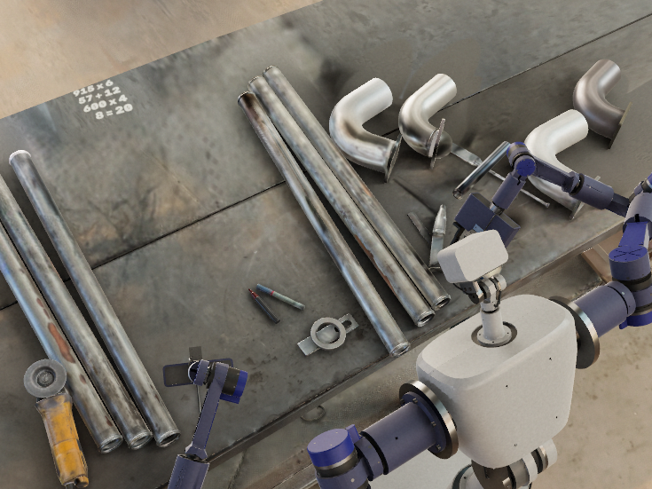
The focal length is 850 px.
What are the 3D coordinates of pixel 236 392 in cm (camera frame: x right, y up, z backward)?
(-17.7, -29.3, -168.9)

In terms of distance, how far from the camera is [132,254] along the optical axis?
2.22 metres

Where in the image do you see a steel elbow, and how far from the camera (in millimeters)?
[418,138], 2445 millimeters

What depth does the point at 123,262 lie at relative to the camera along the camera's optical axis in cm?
220.0

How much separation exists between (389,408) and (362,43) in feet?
3.94

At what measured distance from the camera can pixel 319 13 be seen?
2806 millimetres

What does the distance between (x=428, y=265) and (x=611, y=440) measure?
4.167ft

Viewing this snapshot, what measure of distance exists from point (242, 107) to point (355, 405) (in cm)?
104.6

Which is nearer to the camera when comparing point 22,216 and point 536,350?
point 536,350

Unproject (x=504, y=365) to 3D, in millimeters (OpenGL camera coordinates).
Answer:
(339, -229, -1623)

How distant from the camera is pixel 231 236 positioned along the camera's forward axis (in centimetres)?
228.0

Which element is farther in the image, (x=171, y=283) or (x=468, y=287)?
(x=171, y=283)

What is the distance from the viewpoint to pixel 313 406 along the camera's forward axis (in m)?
2.09

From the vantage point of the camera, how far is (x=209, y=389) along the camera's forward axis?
1675 millimetres

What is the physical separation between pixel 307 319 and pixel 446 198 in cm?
57.2

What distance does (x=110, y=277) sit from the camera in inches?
85.46

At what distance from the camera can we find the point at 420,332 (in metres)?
2.18

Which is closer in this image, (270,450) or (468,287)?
(468,287)

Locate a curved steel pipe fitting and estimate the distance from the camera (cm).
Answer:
(591, 93), 259.9 cm
